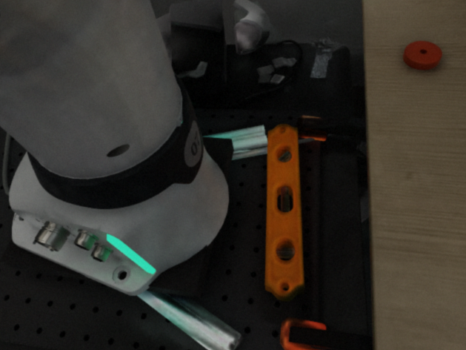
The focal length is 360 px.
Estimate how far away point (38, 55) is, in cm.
13.9
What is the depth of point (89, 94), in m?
0.172
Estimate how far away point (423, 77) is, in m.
0.376
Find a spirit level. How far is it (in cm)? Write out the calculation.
Pixel: (281, 230)
Edges: (266, 212), (301, 212)
Size in the image = 301 - 266 = 35 px
True size: about 3.5 cm
Depth = focal length * true size / size in the image = 360 * 3.5 / 35 = 36.0 cm
